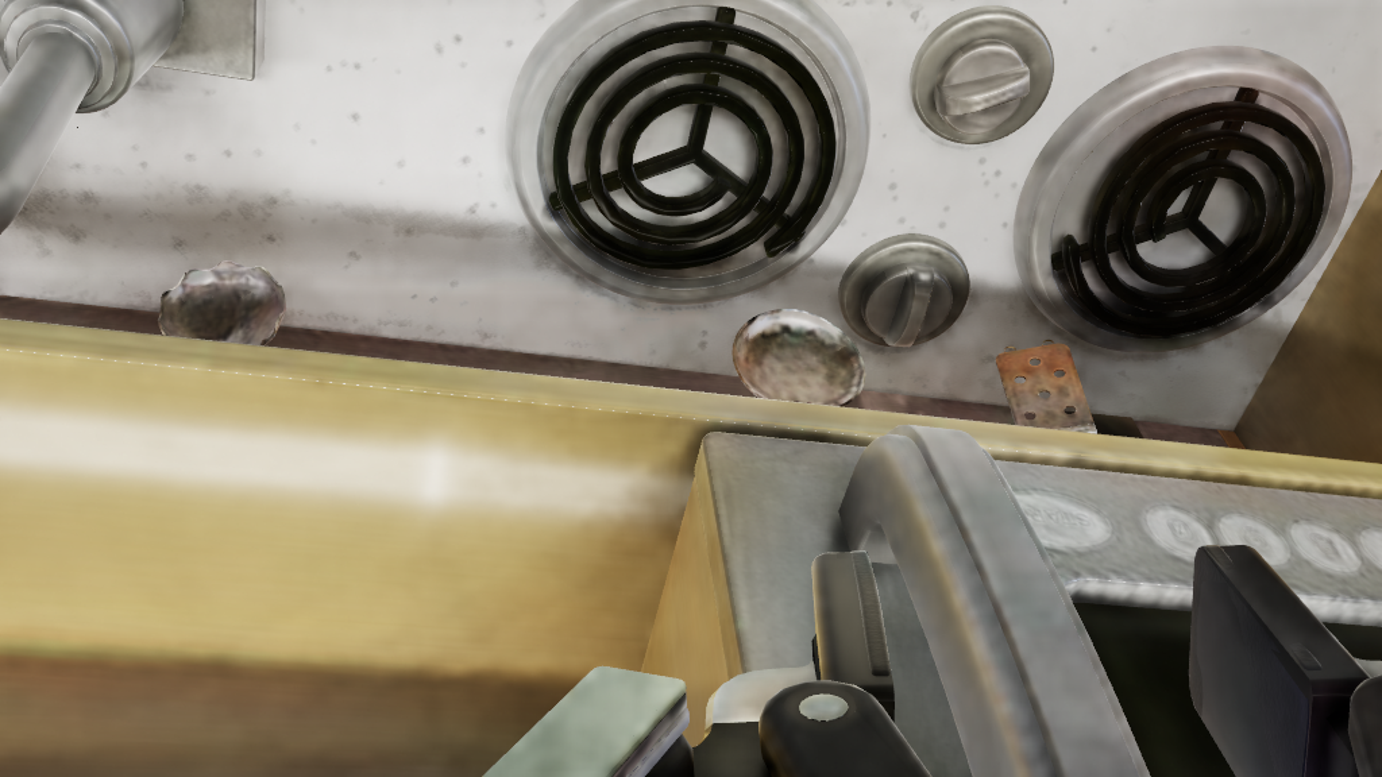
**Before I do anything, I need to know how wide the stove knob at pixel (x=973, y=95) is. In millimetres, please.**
35 millimetres

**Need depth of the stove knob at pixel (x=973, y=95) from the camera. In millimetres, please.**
473 millimetres

